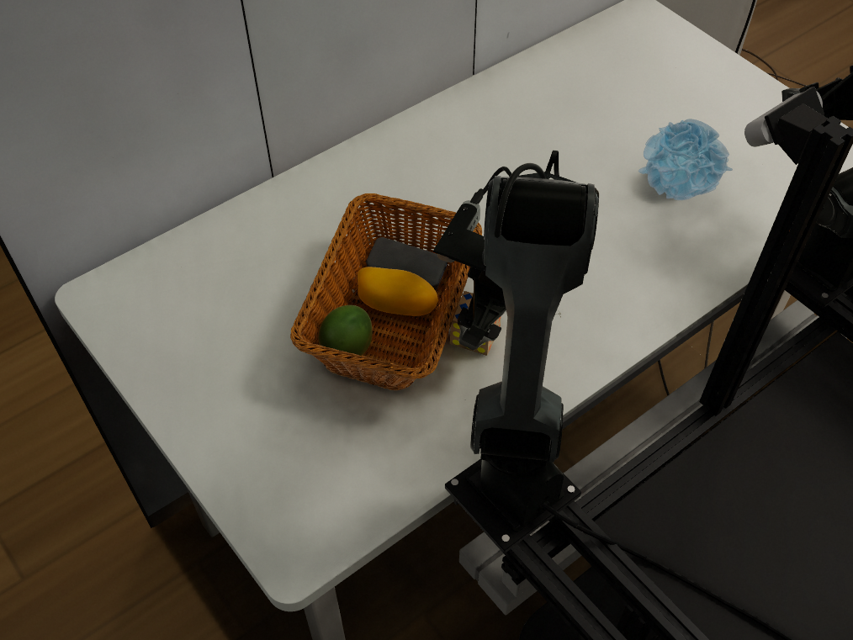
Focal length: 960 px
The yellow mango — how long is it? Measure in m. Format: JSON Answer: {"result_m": 0.11}
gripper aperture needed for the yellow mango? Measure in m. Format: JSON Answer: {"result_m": 0.06}
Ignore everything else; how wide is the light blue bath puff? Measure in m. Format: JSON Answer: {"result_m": 0.12}
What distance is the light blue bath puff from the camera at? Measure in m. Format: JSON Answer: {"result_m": 1.42}
